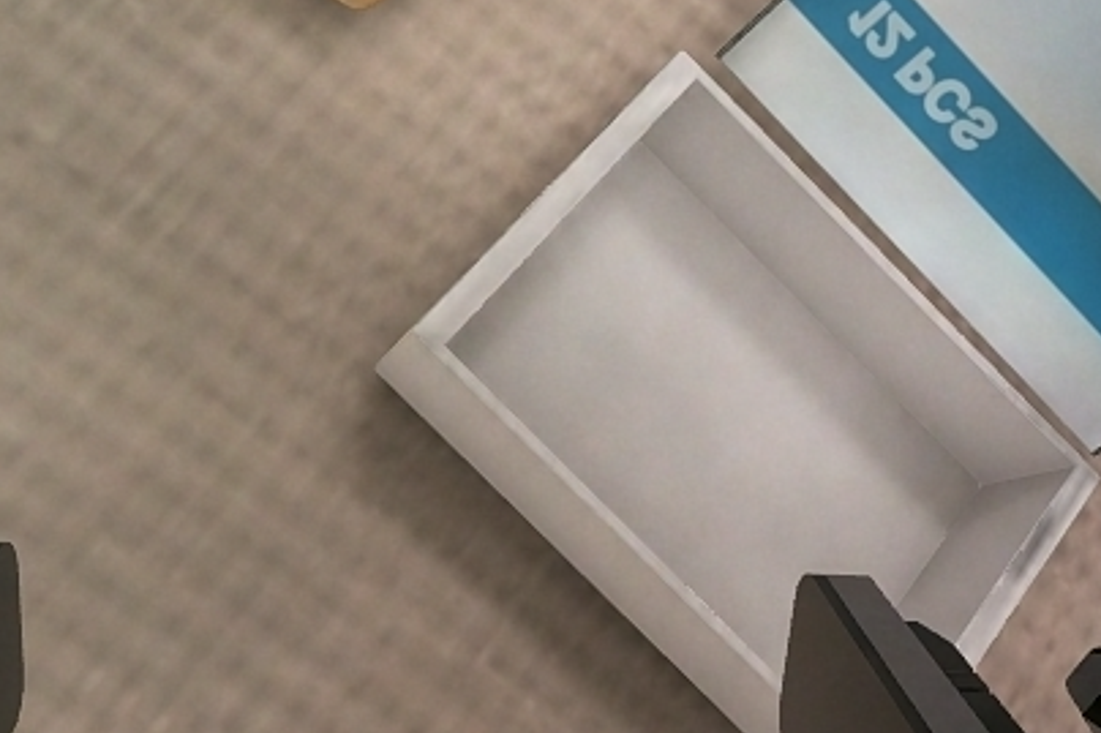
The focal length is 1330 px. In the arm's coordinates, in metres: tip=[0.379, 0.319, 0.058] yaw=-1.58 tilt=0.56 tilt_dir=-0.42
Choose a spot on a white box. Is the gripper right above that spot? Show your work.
White box: at (720, 328)
Where the gripper would land: (258, 640)
Error right in the picture ≈ 0.104 m
Error up in the picture ≈ 0.077 m
Picture right, in the arm's axes = (cos(yaw), sin(yaw)) = (cos(-1.58), sin(-1.58)) = (-0.009, -1.000)
Picture up, in the arm's axes = (-sin(yaw), cos(yaw)) = (1.000, -0.009)
Move = error right · picture right + error up · picture up = 0.104 · (-0.009, -1.000) + 0.077 · (1.000, -0.009) = (0.076, -0.105) m
Goal = tip + move = (0.379, 0.319) + (0.076, -0.105) = (0.455, 0.214) m
Distance to move = √(0.076² + (-0.105)²) = 0.130 m
Lined up (within 0.02 m)? 0.130 ≥ 0.02, so no
